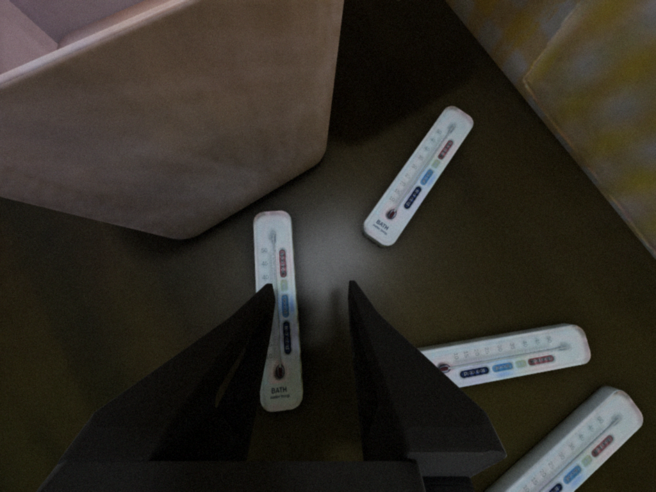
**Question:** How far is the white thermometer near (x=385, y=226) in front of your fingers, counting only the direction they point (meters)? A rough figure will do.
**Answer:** Still 0.07 m.

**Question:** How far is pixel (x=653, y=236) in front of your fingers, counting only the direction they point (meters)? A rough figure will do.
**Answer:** Still 0.08 m.

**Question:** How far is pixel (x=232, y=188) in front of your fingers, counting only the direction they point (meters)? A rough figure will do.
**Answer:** Still 0.05 m.

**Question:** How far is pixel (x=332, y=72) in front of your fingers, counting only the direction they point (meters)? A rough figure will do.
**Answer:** Still 0.06 m.

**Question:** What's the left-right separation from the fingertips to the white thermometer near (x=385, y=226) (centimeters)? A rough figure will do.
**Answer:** Roughly 6 cm right.

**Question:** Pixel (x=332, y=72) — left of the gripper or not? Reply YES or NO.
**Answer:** NO

